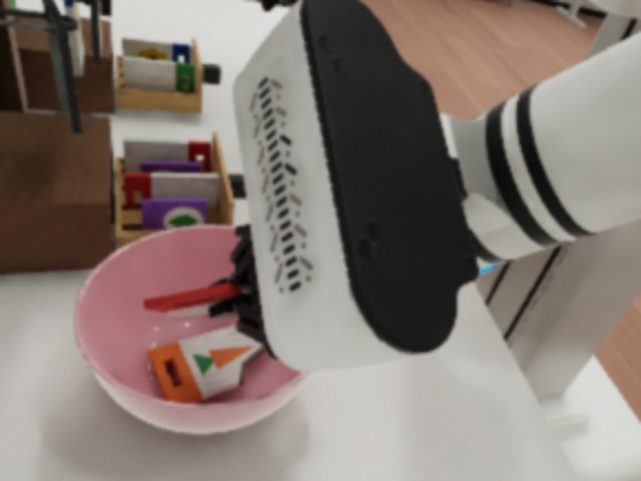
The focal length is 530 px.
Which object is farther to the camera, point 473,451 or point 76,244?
point 76,244

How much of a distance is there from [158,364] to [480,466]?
23.0cm

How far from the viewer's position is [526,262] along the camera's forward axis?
76.8 centimetres

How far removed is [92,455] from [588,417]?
83.9 centimetres

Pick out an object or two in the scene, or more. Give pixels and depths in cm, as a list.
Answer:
- carrot seed packet [227, 355]: 38.4 cm

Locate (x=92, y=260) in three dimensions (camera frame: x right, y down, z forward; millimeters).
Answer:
(-165, 15, 446)

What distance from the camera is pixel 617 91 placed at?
0.450 feet

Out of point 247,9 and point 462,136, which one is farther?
point 247,9

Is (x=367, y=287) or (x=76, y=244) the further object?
(x=76, y=244)

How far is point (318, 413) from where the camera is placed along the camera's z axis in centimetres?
37.9

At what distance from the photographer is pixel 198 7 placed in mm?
926

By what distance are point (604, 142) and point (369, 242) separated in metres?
0.08

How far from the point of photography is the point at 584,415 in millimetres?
873

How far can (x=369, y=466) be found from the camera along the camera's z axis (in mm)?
352

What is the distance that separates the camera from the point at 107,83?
603mm

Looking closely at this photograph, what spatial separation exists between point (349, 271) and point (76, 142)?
0.41 meters

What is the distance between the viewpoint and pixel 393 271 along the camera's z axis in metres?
0.12

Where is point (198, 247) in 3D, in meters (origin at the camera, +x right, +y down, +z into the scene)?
(-0.081, 0.005, 0.404)
